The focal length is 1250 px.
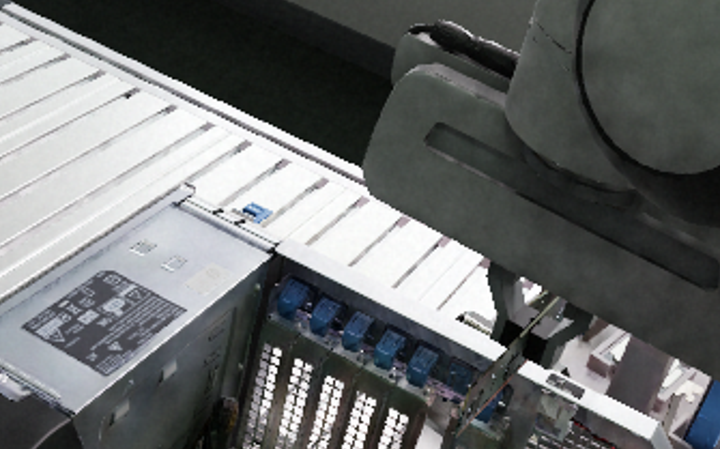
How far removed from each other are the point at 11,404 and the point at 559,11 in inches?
11.35

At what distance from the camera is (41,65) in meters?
1.146

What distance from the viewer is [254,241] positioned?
684 mm

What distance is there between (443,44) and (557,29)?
7.9 centimetres

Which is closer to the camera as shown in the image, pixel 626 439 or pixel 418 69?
pixel 418 69

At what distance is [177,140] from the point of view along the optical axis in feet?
3.562

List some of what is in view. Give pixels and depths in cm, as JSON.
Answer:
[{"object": "memory stick", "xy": [510, 355], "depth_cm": 57.1}]

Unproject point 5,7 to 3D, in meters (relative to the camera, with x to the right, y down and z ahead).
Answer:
(-0.340, -0.209, 1.216)

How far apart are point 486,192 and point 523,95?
0.201 ft

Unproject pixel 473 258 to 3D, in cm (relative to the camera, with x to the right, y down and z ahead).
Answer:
(9.4, 2.8, 102.9)

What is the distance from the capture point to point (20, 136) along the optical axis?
1038 millimetres

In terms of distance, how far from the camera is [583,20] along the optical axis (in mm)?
366

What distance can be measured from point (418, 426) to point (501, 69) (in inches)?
8.90

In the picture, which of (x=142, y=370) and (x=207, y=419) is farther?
(x=207, y=419)

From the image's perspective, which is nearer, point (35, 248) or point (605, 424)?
point (605, 424)

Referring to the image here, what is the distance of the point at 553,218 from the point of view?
1.765 ft

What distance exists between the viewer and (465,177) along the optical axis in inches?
21.84

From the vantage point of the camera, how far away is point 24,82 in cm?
110.9
